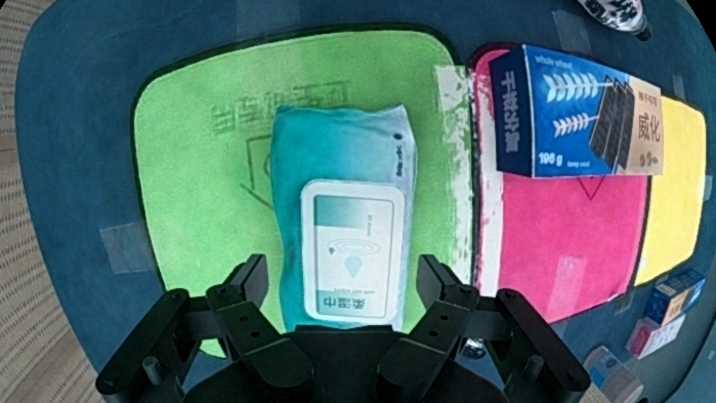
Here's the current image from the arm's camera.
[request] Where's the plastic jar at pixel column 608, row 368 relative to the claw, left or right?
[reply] right
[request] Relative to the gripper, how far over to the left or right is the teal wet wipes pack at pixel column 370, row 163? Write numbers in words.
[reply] two centimetres to the right
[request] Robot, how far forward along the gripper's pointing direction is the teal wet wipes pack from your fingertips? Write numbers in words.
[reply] four centimetres
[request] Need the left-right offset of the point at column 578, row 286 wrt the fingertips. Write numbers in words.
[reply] twenty-seven centimetres to the right
